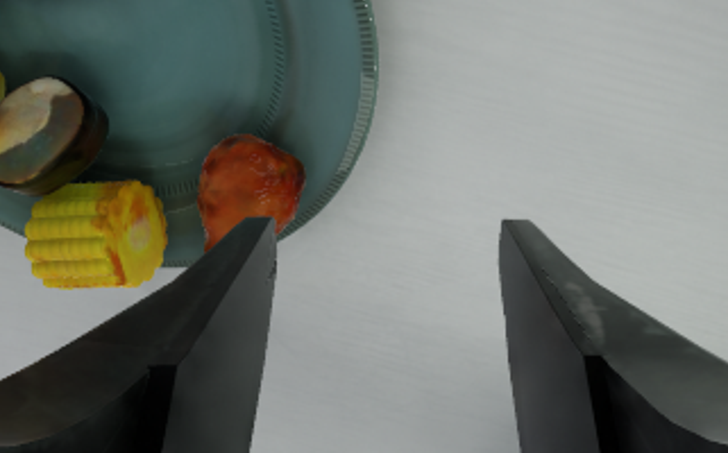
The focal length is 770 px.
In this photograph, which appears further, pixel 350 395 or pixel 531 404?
pixel 350 395

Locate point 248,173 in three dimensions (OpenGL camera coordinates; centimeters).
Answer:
(-4.2, 2.1, -28.8)

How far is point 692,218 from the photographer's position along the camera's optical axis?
1.013ft

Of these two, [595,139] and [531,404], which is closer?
[531,404]

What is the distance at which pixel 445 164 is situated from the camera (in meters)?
0.32

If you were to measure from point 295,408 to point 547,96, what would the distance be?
23.8 cm

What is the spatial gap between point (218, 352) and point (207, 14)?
208 mm

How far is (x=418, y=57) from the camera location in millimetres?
286

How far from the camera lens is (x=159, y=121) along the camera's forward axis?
32.1 cm

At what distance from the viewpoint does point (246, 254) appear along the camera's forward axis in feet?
0.40

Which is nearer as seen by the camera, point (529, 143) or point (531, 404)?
point (531, 404)

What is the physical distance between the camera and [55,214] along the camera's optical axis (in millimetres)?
309

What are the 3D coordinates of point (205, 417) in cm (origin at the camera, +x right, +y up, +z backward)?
(-1.9, -2.2, -9.9)

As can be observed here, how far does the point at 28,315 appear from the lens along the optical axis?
0.43m

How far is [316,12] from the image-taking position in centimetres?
25.9

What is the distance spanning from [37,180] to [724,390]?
27.2 cm

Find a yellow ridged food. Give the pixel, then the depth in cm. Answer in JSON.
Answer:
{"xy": [71, 220], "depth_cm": 30.3}

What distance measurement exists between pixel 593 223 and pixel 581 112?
5.5 cm

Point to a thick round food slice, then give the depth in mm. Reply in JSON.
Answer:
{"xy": [48, 112], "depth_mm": 292}
